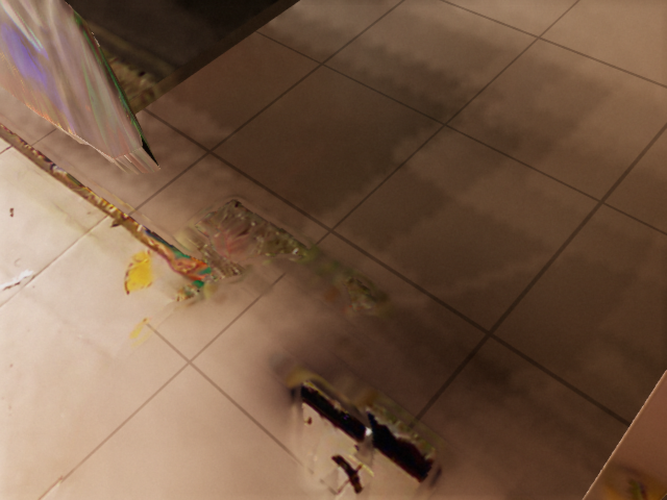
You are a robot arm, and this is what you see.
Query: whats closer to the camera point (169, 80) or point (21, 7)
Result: point (21, 7)
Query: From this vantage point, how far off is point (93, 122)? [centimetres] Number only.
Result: 63.5
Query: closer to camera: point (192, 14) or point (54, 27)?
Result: point (54, 27)
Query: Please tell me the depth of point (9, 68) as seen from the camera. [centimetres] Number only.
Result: 68.8
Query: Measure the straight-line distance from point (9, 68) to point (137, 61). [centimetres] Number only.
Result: 12.9
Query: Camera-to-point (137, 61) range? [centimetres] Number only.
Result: 69.7
